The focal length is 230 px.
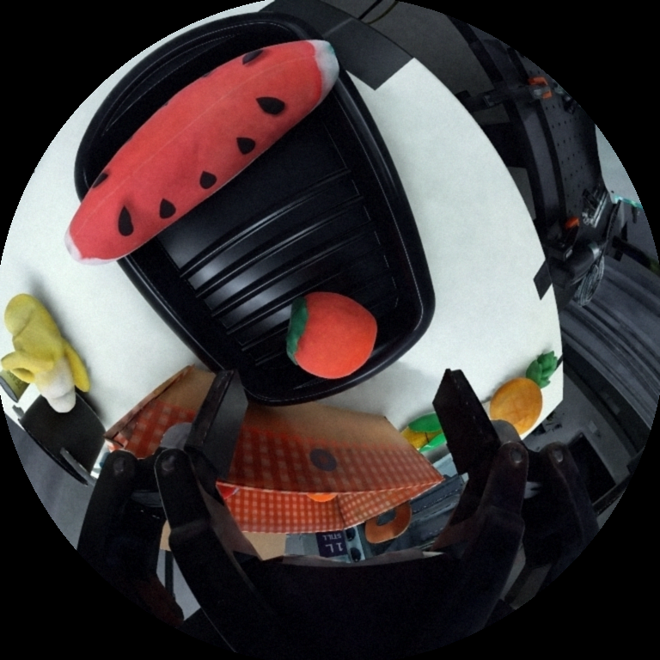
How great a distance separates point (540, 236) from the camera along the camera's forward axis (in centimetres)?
21.5

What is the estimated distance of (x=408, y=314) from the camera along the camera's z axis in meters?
0.153

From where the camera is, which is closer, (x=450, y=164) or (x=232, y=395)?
(x=232, y=395)

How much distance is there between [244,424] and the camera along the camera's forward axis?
0.136m

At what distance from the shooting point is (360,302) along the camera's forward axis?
0.162m

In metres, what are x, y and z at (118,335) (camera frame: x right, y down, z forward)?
(-0.177, 0.005, 0.136)

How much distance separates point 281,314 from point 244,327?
0.092 feet

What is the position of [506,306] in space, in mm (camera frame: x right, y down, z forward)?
(190, -25, 198)

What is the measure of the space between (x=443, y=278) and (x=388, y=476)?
16.1 cm

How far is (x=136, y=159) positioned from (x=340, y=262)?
0.126 metres

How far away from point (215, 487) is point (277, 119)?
0.136 metres

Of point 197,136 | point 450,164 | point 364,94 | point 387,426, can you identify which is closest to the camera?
point 197,136

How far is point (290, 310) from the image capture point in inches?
6.15

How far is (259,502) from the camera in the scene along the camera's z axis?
21.6cm

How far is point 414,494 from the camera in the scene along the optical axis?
18.9cm

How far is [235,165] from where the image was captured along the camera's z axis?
0.253 ft

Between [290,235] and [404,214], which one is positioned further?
[290,235]
